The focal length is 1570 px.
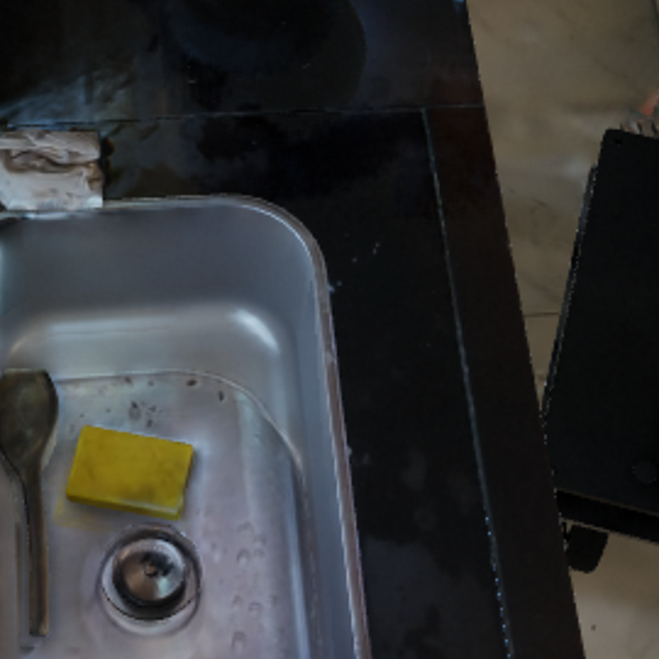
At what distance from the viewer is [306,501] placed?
4.899 feet

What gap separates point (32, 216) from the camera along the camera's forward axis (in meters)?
1.419

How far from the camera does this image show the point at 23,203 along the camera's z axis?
1.414 metres

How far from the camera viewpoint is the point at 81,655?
143.1 centimetres

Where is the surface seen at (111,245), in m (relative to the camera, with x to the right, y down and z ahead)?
(-0.207, -0.079, 1.475)

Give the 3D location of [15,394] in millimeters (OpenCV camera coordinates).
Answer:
(-307, 63, 1529)

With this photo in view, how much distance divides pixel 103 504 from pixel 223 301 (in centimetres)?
24.2

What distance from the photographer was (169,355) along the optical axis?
5.153 ft

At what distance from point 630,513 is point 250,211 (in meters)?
0.756

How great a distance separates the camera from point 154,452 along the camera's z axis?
1498 millimetres

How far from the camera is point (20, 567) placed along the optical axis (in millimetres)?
1463

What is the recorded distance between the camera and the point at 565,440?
189.3cm

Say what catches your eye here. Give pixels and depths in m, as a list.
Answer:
- steel sink (137, 298): 1.565 m
